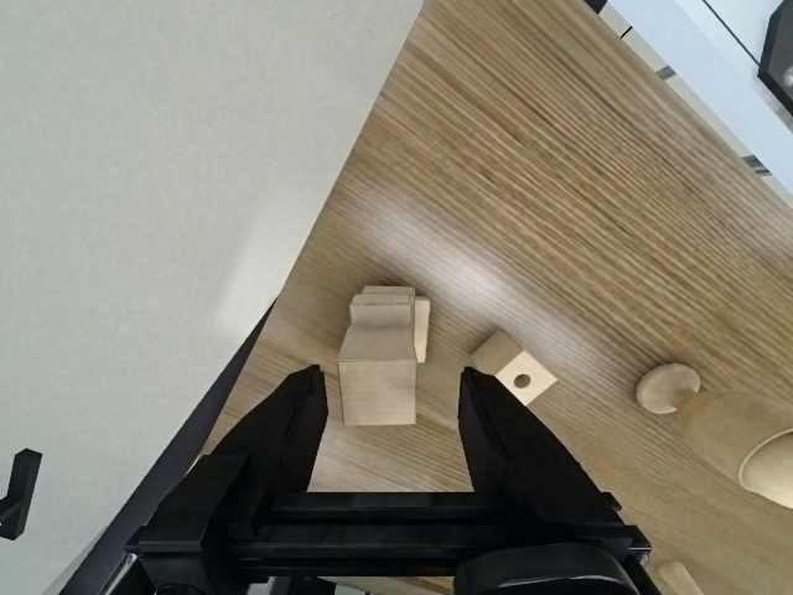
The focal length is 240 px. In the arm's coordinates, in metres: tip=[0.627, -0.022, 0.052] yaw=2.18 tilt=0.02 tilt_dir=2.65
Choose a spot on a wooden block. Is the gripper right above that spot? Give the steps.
Wooden block: pixel (389, 306)
Spot straight below the gripper: (392, 354)
Offset right in the picture: about -0.001 m
Offset up in the picture: about 0.025 m
Picture right, in the arm's axes = (cos(yaw), sin(yaw)) = (cos(2.18), sin(2.18)) = (-0.572, 0.820)
Picture up, in the arm's axes = (-sin(yaw), cos(yaw)) = (-0.820, -0.572)
Move = offset right * picture right + offset up * picture up = -0.001 * (-0.572, 0.820) + 0.025 * (-0.820, -0.572) = (-0.020, -0.015) m
Goal = tip + move = (0.627, -0.022) + (-0.020, -0.015) = (0.607, -0.037) m
Length of the move = sqrt((-0.020)^2 + (-0.015)^2) = 0.025 m
Lined up (within 0.02 m)? 0.025 >= 0.02, so no
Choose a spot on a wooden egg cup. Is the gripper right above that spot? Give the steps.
Wooden egg cup: pixel (735, 423)
Spot straight below the gripper: (392, 354)
Offset right in the picture: about 0.181 m
Offset up in the picture: about -0.040 m
Picture right, in the arm's axes = (cos(yaw), sin(yaw)) = (cos(2.18), sin(2.18)) = (-0.572, 0.820)
Picture up, in the arm's axes = (-sin(yaw), cos(yaw)) = (-0.820, -0.572)
Move = offset right * picture right + offset up * picture up = 0.181 * (-0.572, 0.820) + (-0.040) * (-0.820, -0.572) = (-0.071, 0.171) m
Goal = tip + move = (0.627, -0.022) + (-0.071, 0.171) = (0.556, 0.149) m
Length of the move = sqrt((-0.071)^2 + 0.171^2) = 0.185 m
Lined up (within 0.02 m)? 0.185 >= 0.02, so no
